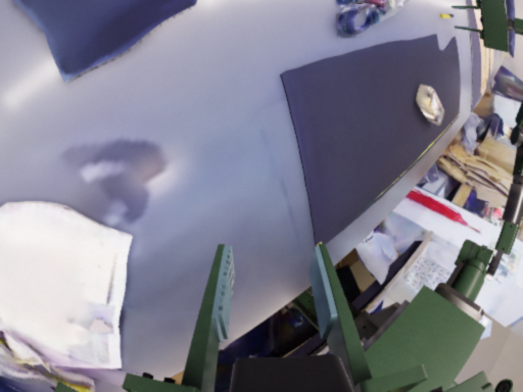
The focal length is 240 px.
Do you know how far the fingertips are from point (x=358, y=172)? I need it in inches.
roughly 12.5 in
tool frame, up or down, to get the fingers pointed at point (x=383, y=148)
down
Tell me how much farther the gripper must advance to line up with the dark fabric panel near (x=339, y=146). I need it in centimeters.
roughly 23.8 cm
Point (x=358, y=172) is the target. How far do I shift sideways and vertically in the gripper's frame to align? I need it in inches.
6.5 in to the right and 2.3 in down
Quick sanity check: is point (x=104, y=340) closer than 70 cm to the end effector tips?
yep
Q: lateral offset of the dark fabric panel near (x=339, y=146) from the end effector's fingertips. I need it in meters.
0.113 m to the right
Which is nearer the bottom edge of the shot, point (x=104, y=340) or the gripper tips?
point (x=104, y=340)
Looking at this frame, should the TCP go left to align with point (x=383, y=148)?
nope
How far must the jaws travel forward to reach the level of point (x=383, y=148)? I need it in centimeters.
roughly 30.9 cm
